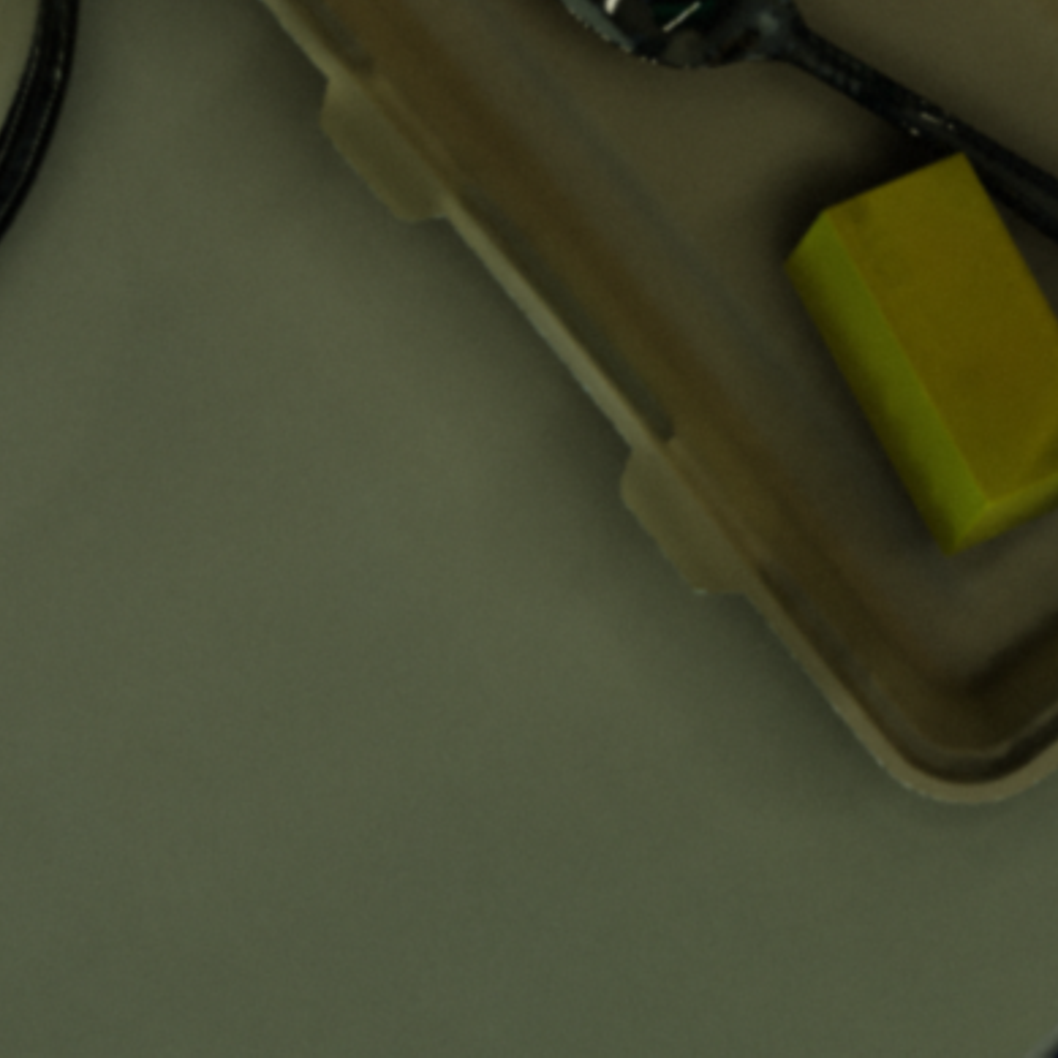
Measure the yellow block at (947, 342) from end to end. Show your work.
True span ≈ 6.3 cm
Opposite edges: (864, 192), (1043, 513)
Apparent span = √((1043 - 864)² + (513 - 192)²) = 368 px
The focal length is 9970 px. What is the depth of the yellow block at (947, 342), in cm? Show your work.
Depth = focal length · true span / apparent span = 9970 · 6.3 / 368 = 170.7 cm
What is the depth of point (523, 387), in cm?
173.0
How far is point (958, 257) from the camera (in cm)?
170.2
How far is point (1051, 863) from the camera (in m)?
1.711
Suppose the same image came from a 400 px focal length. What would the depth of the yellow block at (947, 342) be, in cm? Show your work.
Depth = focal length · true span / apparent span = 400 · 6.3 / 368 = 6.8 cm
